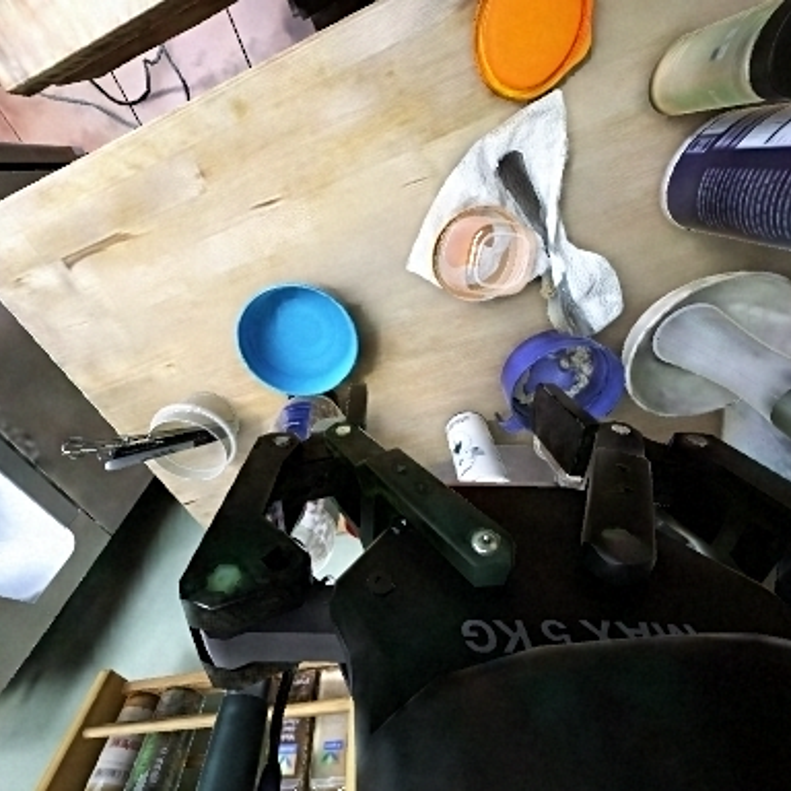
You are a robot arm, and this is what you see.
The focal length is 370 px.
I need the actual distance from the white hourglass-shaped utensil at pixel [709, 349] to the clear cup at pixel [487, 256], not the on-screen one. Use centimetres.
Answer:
22.6 centimetres
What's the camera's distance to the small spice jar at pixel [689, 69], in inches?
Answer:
9.4 inches
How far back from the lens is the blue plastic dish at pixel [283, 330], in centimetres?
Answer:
38.7 centimetres
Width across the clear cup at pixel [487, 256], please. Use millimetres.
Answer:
78 millimetres
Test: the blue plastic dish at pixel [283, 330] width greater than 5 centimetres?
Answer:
yes
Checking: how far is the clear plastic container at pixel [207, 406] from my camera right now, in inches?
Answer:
16.0 inches
